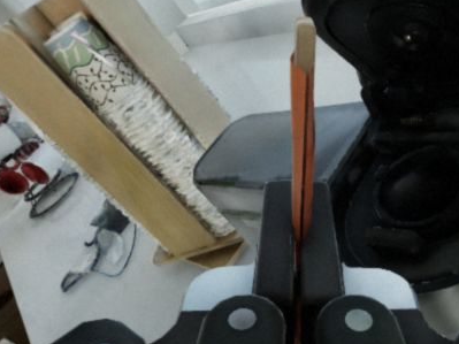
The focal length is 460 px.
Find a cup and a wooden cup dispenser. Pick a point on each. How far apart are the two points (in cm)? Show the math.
Cup: at (107, 91), depth ≈ 60.7 cm
Wooden cup dispenser: at (60, 116), depth ≈ 62.2 cm
Difference across the image ≈ 7.7 cm
Depth difference = 62.2 - 60.7 = 1.5 cm
Distance = sqrt(difference across the image^2 + depth difference^2) = sqrt(7.7^2 + 1.5^2) = 7.8 cm
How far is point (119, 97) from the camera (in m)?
0.613
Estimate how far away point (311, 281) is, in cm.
7.7
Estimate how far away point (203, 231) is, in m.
0.729
